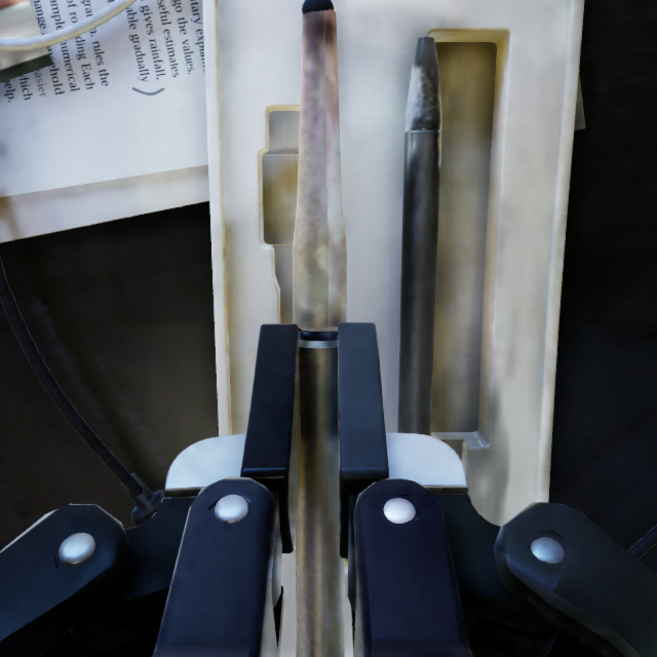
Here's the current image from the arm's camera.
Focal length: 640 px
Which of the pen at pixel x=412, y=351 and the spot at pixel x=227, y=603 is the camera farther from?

pen at pixel x=412, y=351

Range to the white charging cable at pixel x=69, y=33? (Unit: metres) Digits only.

0.167

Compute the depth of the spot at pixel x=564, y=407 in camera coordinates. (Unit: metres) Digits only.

0.196

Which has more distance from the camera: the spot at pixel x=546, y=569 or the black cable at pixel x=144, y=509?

black cable at pixel x=144, y=509

